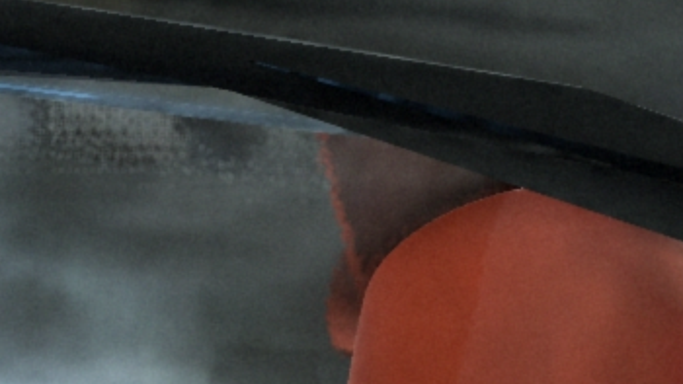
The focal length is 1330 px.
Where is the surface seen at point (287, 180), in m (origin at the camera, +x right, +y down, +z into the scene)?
(-0.007, -0.001, 0.161)

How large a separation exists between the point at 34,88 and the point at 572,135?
0.068ft

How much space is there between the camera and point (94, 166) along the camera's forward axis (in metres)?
0.16

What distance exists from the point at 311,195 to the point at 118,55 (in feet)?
0.40

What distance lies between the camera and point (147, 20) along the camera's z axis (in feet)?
0.14

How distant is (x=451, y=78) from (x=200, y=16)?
10 mm

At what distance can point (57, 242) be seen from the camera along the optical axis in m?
0.17

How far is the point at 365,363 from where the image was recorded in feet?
0.53

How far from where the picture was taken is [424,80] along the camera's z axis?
4.4 cm

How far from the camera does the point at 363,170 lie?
0.527ft

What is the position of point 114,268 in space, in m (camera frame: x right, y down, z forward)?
(-0.030, 0.010, 0.174)

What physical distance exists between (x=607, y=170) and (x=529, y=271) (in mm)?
108

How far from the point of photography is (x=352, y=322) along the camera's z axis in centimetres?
18.6

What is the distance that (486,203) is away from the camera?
16.4 cm

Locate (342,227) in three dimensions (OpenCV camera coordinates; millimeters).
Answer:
(0, 4, 169)

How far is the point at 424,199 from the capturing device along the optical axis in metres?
0.17

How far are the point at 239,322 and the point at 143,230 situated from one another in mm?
24
